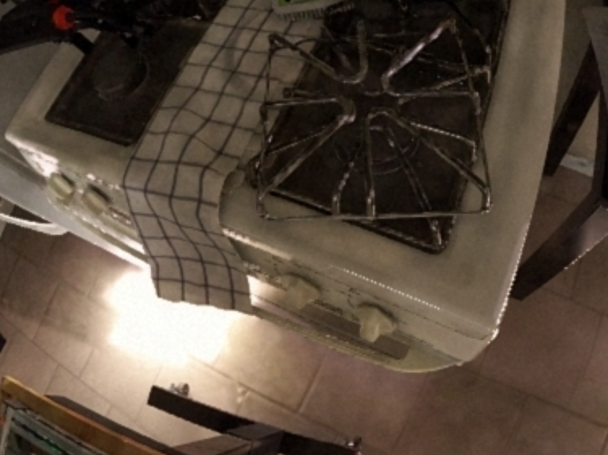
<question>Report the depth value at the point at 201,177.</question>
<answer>around 0.454 metres</answer>
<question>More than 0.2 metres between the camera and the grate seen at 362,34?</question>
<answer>yep</answer>
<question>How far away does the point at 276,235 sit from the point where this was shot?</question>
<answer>around 0.429 metres</answer>
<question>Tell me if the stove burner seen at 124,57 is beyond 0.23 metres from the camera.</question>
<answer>yep</answer>
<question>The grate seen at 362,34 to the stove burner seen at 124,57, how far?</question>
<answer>around 0.367 metres</answer>
